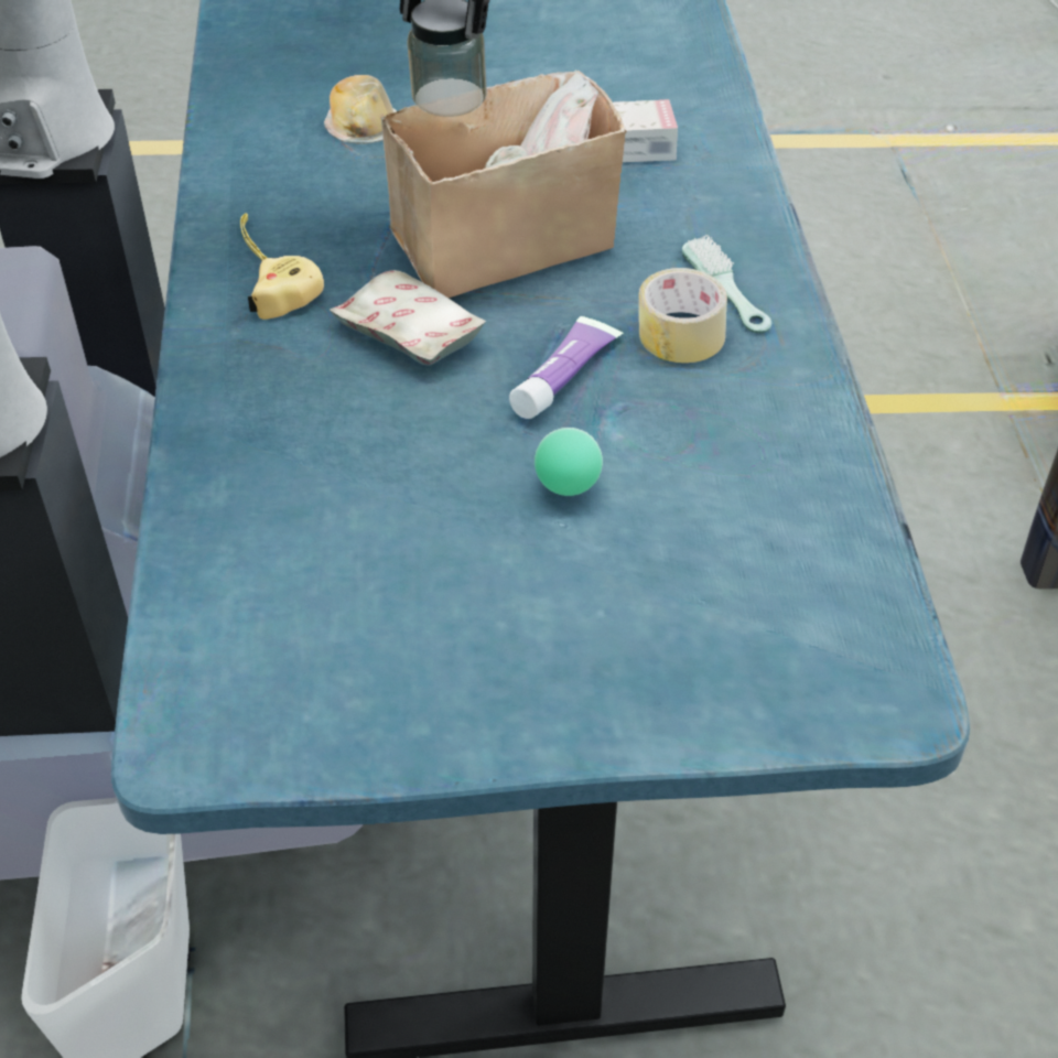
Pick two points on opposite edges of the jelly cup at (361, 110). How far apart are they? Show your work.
Physical span ≈ 8.3 cm
Opposite edges: (354, 143), (369, 75)
Span in the image = sqrt((369 - 354)^2 + (143 - 75)^2) = 70 px
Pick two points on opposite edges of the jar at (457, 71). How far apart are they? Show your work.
Physical span ≈ 7.8 cm
Opposite edges: (410, 73), (485, 70)
Span in the image = sqrt((485 - 410)^2 + (73 - 70)^2) = 75 px
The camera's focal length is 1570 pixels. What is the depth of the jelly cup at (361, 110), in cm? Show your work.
Depth = focal length * physical span / span in the image = 1570 * 8.3 / 70 = 186.2 cm
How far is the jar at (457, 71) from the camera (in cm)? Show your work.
Depth = focal length * physical span / span in the image = 1570 * 7.8 / 75 = 163.3 cm
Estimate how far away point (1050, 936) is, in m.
2.06
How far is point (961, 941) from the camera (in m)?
2.05
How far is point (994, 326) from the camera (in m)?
2.91
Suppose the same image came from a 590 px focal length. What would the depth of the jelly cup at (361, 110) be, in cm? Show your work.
Depth = focal length * physical span / span in the image = 590 * 8.3 / 70 = 70.0 cm
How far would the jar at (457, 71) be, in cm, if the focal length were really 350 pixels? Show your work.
Depth = focal length * physical span / span in the image = 350 * 7.8 / 75 = 36.4 cm
